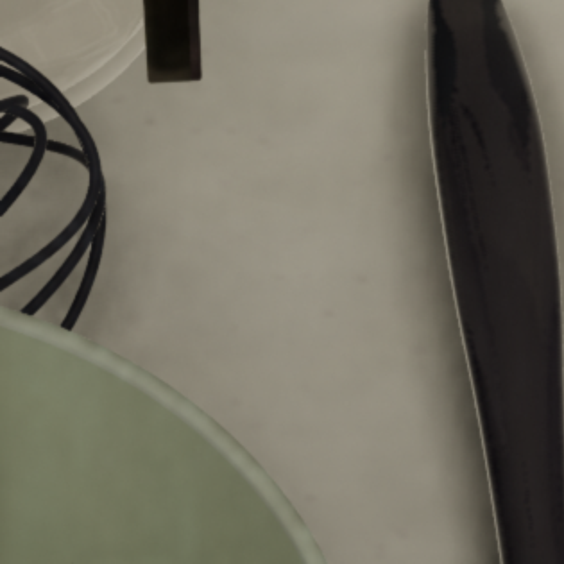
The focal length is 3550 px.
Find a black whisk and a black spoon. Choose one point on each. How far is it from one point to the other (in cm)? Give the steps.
Black whisk: pixel (24, 79), depth ≈ 53.9 cm
Black spoon: pixel (487, 187), depth ≈ 55.5 cm
Difference across the image ≈ 7.2 cm
Depth difference = 55.5 - 53.9 = 1.6 cm
Total distance = √(difference across the image² + depth difference²) = √(7.2² + 1.6²) = 7.4 cm
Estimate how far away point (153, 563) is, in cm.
46.7
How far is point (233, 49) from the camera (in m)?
0.59
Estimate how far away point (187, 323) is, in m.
0.55
